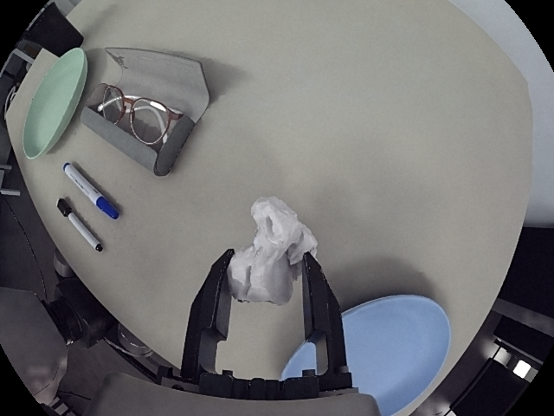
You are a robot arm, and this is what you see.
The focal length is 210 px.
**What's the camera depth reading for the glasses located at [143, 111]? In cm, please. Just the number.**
16.3

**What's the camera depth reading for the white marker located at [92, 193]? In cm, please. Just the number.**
17.1

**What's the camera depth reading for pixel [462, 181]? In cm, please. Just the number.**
18.0

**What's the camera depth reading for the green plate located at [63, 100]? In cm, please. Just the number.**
18.4

